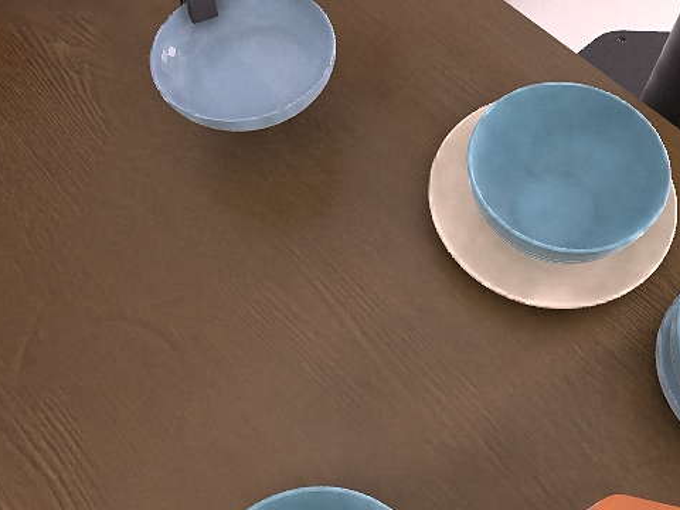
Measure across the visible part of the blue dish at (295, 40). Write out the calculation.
Actual size ≈ 13.7 cm
Edges: (150, 65), (332, 65)
Size in pixels = 332 - 150 = 182 px
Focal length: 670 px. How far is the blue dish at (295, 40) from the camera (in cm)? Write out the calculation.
Depth = focal length × actual size / size in pixels = 670 × 13.7 / 182 = 50.4 cm
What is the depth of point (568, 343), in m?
0.487
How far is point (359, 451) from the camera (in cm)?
45.0
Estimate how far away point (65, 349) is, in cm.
47.5
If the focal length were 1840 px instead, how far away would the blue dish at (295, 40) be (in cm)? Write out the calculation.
Depth = focal length × actual size / size in pixels = 1840 × 13.7 / 182 = 138.5 cm
